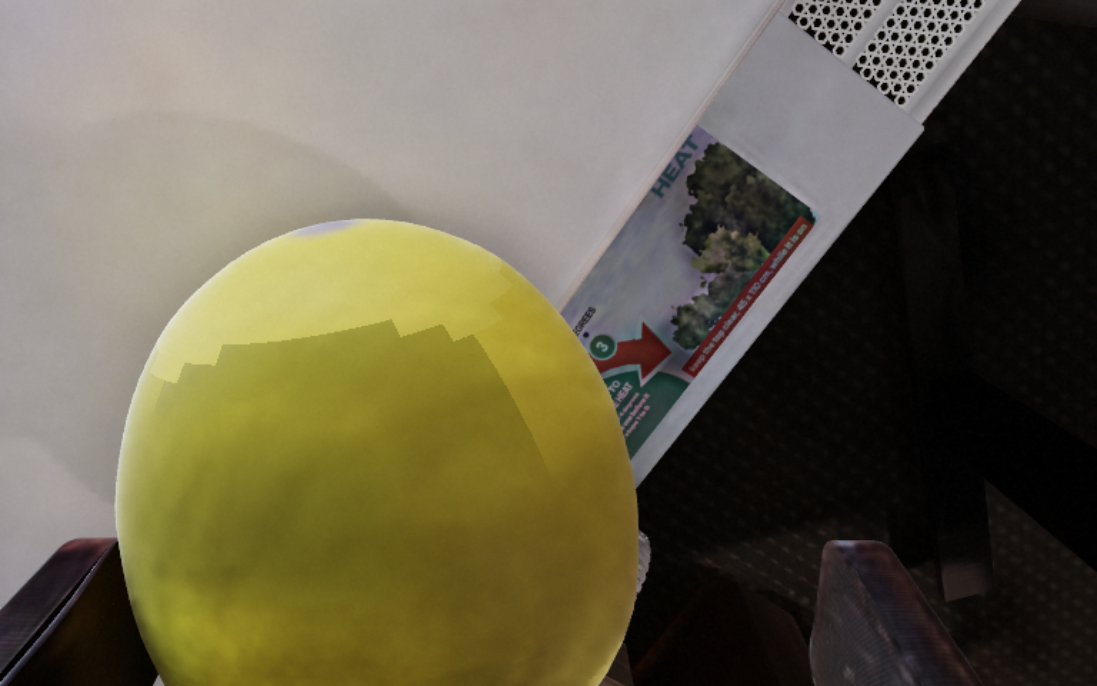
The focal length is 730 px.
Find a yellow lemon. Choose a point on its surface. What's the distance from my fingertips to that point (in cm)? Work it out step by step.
Where the fingertips would meet: pixel (488, 531), depth ≈ 10.4 cm
Yellow lemon: pixel (354, 419), depth ≈ 7.0 cm
Ahead = object depth - fingertip depth = 7.0 - 10.4 = -3.4 cm
Right of the fingertips ≈ -1.0 cm
Down from the fingertips ≈ -2.0 cm
Distance = √(ahead² + right² + down²) = √((-3.4)² + (-1.0)² + (-2.0)²) = 4.1 cm
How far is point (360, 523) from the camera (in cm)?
7.0
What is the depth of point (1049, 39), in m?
0.844
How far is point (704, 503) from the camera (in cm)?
102.9
